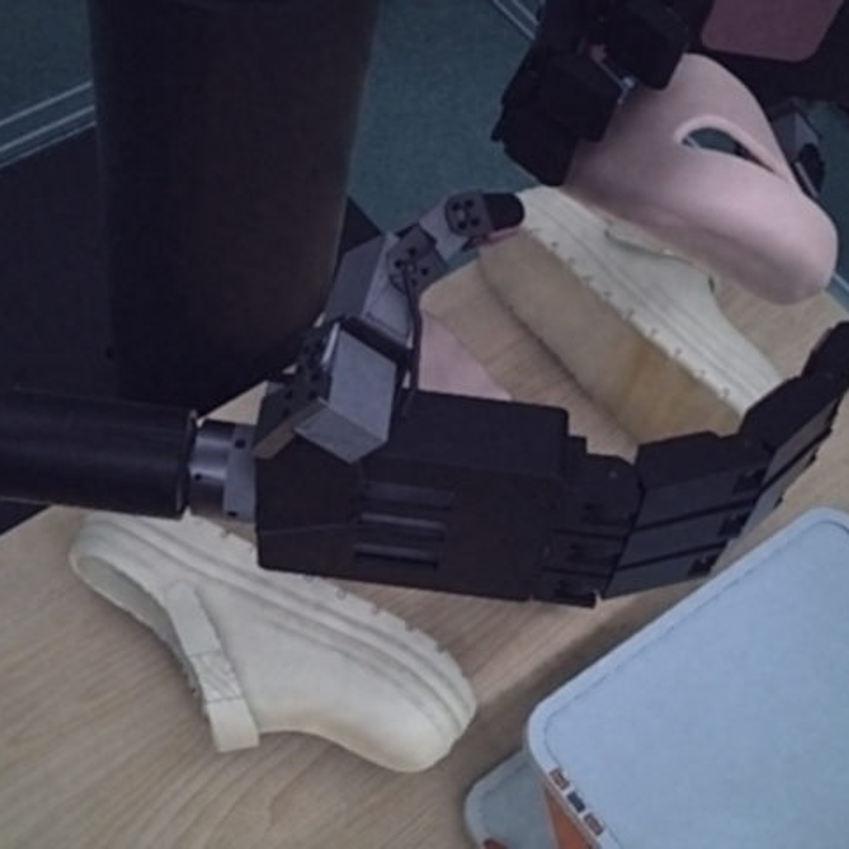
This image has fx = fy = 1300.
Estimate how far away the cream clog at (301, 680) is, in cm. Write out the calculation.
Physical size ≈ 26.0 cm
Edges: (71, 564), (445, 753)
Size in pixels = sqrt((445 - 71)^2 + (753 - 564)^2) = 419 px
Depth = focal length * physical size / size in pixels = 1300 * 26.0 / 419 = 80.7 cm
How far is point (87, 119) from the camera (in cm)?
182.7
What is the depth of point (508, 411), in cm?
55.4
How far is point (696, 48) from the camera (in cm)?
69.7
